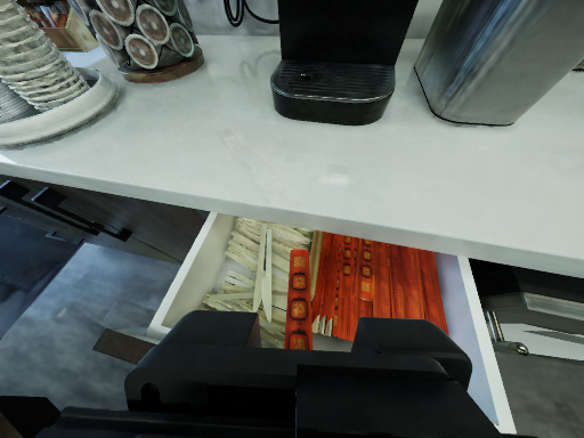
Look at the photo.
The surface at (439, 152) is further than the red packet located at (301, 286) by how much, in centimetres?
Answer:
7.2
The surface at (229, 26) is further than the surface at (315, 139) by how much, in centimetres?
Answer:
25.9
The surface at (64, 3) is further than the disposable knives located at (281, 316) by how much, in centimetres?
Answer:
21.0
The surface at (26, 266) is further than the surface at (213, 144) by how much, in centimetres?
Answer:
83.5
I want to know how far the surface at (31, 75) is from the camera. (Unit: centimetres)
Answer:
26.4
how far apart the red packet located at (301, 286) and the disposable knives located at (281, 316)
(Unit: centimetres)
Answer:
13.0
